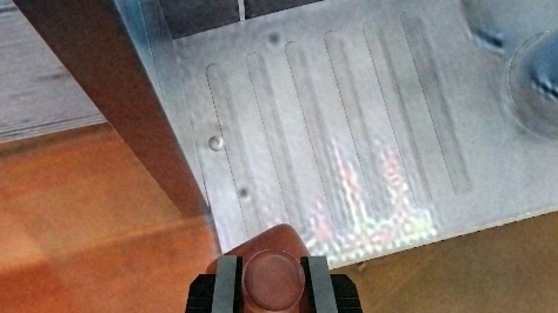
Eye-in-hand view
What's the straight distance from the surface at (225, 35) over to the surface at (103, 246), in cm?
~10.8 cm.
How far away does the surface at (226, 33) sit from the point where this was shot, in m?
~0.309 m.
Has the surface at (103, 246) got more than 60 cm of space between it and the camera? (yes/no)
No.
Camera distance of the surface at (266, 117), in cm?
~30.1 cm.
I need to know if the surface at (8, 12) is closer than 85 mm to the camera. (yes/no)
No.
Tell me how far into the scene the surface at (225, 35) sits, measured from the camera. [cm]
~30.9 cm.
